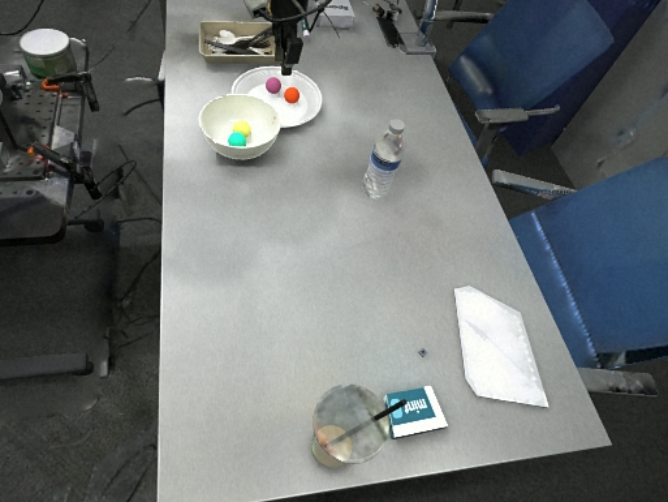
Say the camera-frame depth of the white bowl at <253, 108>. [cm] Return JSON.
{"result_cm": 107.6}
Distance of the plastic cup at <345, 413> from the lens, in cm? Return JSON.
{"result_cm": 60.4}
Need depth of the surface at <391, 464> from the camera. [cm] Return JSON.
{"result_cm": 73.7}
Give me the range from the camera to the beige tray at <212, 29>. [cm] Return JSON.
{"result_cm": 127.2}
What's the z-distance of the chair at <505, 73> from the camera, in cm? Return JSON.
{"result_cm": 160.6}
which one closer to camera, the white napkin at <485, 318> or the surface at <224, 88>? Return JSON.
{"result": "white napkin at <485, 318>"}
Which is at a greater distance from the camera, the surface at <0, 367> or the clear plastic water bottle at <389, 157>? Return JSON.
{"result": "surface at <0, 367>"}
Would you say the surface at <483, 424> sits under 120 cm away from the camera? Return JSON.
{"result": true}
